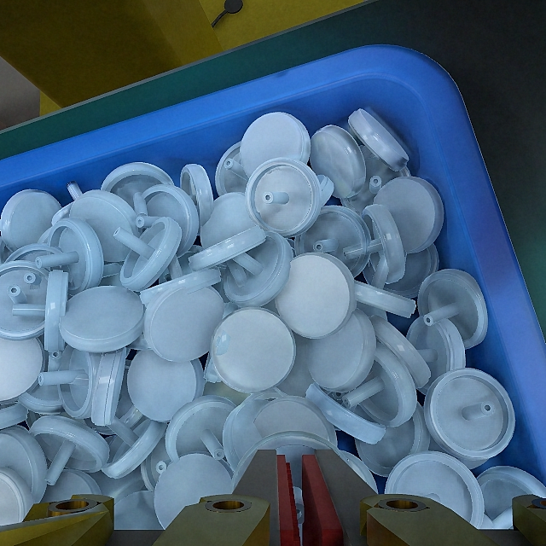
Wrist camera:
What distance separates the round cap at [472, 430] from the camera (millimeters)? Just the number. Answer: 200
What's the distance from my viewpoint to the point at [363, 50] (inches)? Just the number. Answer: 9.2
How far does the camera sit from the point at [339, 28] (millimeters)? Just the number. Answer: 274
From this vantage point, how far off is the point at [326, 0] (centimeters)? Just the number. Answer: 79.5
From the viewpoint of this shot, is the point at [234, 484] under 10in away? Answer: Yep.
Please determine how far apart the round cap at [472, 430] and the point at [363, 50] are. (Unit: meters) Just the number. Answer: 0.157
